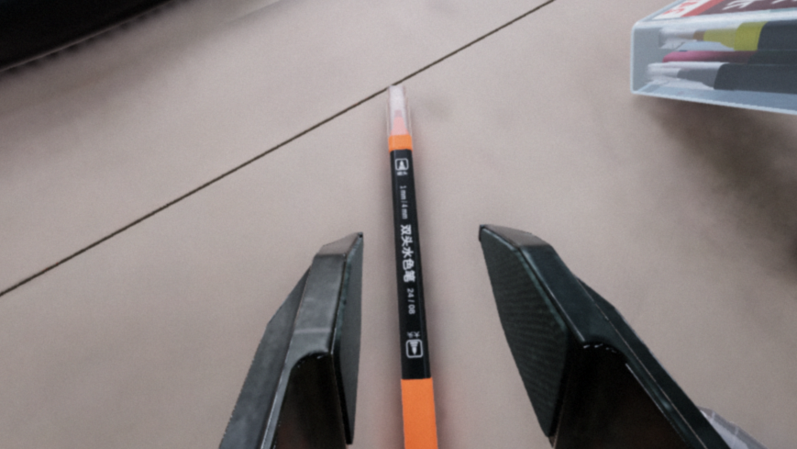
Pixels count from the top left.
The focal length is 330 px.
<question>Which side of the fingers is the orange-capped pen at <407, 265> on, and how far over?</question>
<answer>left 0.004 metres</answer>
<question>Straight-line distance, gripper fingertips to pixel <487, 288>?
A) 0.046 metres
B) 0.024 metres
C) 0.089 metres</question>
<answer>A) 0.046 metres</answer>
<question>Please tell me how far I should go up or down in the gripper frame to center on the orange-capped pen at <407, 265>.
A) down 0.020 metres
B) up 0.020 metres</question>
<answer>A) down 0.020 metres</answer>
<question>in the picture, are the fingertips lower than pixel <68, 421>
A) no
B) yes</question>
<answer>A) no</answer>
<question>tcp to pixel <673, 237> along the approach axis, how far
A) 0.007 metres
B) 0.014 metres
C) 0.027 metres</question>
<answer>C) 0.027 metres</answer>
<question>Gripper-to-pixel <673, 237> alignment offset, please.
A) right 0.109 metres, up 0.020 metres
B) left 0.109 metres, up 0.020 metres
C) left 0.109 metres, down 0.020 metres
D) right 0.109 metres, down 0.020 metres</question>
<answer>D) right 0.109 metres, down 0.020 metres</answer>
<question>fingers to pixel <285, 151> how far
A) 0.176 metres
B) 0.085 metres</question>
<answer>B) 0.085 metres</answer>
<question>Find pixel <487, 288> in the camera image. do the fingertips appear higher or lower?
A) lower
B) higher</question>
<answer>B) higher</answer>
